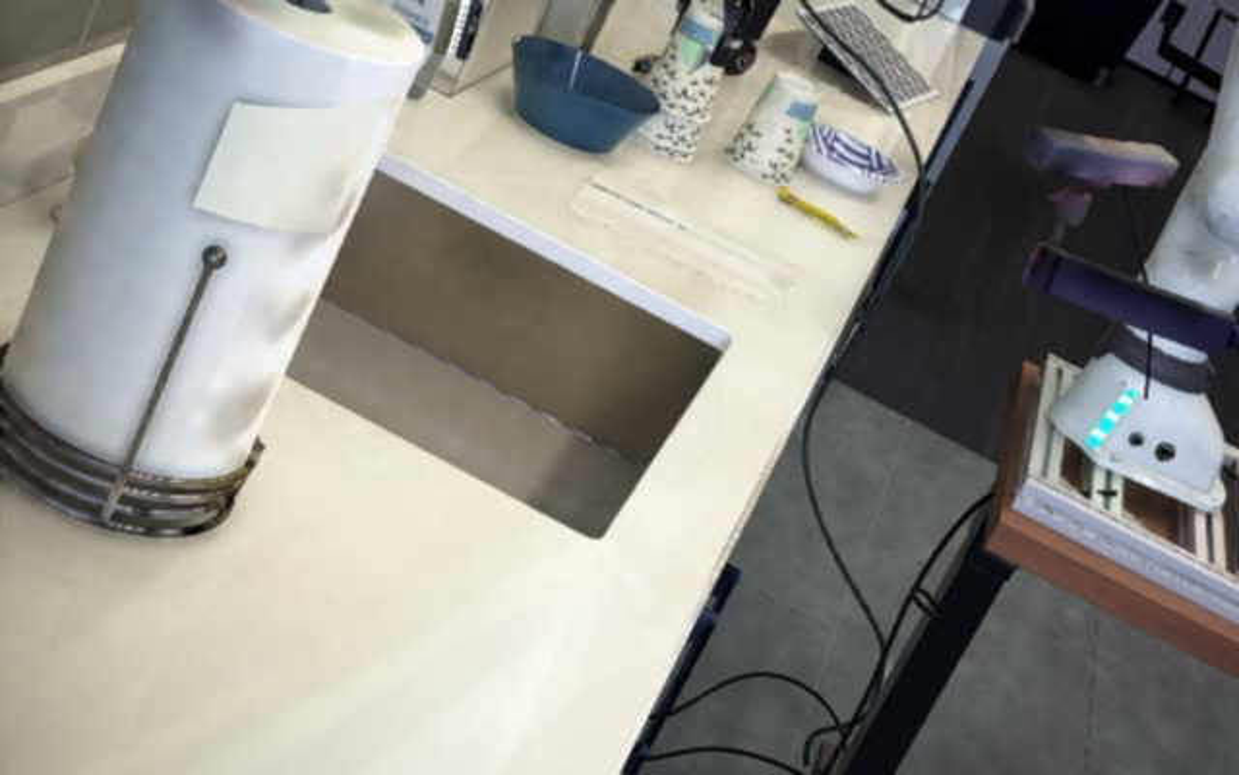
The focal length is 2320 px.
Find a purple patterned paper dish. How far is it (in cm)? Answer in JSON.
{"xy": [868, 167], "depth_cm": 289.2}
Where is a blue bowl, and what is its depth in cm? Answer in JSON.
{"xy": [566, 92], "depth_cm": 241.4}
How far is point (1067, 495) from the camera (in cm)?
247.1
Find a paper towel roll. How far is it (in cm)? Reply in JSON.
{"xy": [254, 210], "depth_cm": 129.5}
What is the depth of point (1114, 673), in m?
4.18
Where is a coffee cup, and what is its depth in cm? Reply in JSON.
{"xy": [771, 130], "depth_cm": 266.8}
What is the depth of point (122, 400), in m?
1.34
